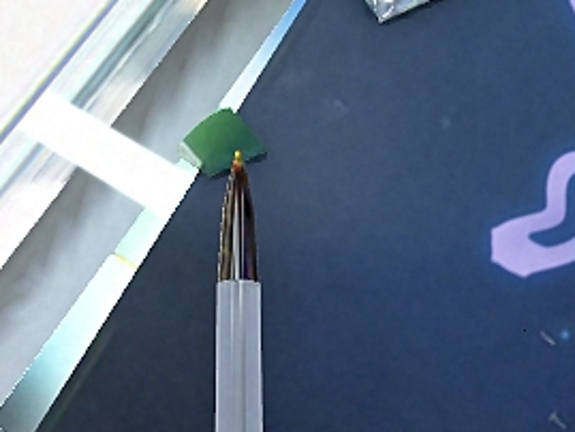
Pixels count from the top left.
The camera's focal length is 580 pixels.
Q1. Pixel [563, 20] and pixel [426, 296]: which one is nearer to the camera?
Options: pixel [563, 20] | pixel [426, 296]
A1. pixel [426, 296]

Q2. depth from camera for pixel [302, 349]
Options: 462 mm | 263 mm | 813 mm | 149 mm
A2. 149 mm

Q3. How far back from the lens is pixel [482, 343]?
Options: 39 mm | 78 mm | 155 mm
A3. 155 mm

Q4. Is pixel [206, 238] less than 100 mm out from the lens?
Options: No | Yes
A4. No

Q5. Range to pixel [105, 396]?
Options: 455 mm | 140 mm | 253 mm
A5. 140 mm

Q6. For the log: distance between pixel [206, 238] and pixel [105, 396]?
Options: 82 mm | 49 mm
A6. 49 mm

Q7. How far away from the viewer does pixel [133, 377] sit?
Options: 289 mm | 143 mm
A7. 143 mm

